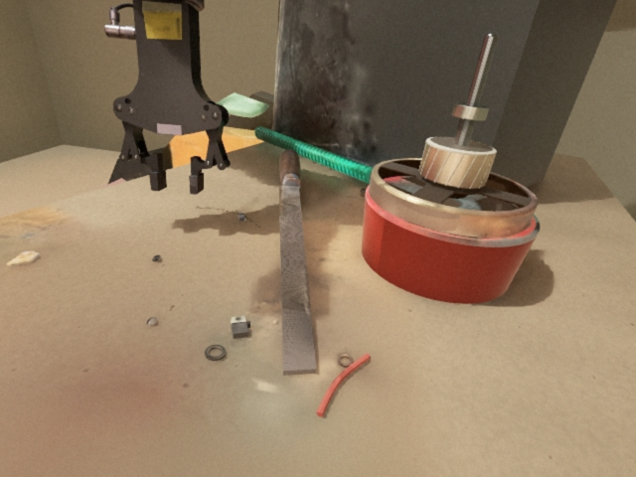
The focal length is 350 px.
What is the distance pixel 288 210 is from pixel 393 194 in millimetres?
138

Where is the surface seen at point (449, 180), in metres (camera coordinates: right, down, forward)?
(0.106, -0.047, 0.279)

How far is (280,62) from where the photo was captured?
631 mm

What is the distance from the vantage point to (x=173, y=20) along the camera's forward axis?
266mm

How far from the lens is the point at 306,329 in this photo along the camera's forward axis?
232 millimetres

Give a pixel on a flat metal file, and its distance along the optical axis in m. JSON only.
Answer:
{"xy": [294, 289], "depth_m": 0.265}

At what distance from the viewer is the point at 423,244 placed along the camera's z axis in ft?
0.858

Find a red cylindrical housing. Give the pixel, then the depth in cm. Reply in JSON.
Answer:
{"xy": [470, 261], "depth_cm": 25.8}

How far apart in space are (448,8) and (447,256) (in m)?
0.339

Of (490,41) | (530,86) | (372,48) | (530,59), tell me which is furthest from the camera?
(372,48)

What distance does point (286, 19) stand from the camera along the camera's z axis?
1.950 ft

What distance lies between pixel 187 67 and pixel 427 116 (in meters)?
0.324

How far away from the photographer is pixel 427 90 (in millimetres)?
464

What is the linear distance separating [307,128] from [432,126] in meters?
0.243

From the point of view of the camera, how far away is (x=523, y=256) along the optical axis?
0.276 meters

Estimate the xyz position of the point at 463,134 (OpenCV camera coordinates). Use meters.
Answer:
(0.118, -0.084, 0.281)

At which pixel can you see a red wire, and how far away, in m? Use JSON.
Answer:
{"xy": [320, 413], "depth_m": 0.182}

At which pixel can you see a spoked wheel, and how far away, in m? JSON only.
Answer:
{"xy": [461, 159], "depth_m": 0.269}

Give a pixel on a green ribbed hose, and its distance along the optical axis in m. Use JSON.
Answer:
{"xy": [360, 170], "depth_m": 0.513}

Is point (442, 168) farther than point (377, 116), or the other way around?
point (377, 116)

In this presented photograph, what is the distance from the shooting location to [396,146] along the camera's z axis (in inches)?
20.47

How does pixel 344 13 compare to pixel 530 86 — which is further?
pixel 344 13
